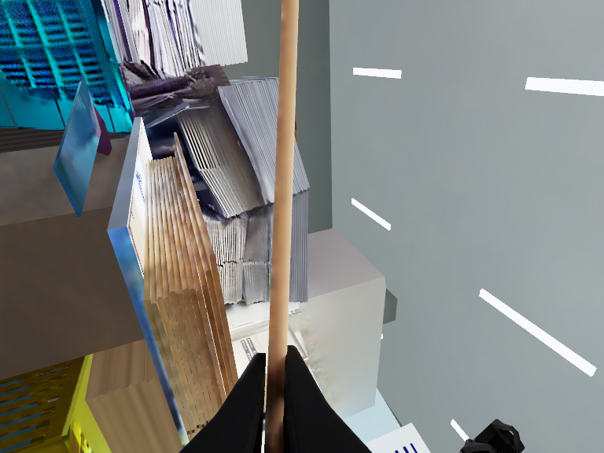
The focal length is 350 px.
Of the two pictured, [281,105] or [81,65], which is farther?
[81,65]

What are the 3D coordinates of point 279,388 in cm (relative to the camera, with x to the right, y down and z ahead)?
(-0.6, 4.2, 9.2)

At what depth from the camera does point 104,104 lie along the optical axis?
0.949 meters

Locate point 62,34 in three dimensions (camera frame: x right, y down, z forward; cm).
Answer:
(-59.2, -47.6, 86.7)

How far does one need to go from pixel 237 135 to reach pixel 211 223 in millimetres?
315

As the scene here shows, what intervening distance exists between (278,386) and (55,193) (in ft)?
1.895

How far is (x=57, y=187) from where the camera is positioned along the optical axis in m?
0.551

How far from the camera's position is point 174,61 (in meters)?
1.014

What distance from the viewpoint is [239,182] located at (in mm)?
1183

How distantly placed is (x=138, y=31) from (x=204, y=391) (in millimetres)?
983

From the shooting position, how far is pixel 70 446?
0.462 metres

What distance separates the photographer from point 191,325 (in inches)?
13.58

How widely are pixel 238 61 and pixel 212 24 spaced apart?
124 millimetres

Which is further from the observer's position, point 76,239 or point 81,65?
point 81,65

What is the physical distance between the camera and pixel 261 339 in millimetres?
1330

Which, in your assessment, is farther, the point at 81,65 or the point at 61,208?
the point at 81,65

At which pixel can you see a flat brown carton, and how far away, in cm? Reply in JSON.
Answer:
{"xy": [278, 344], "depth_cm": 9.3}

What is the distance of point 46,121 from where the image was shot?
3.025 ft
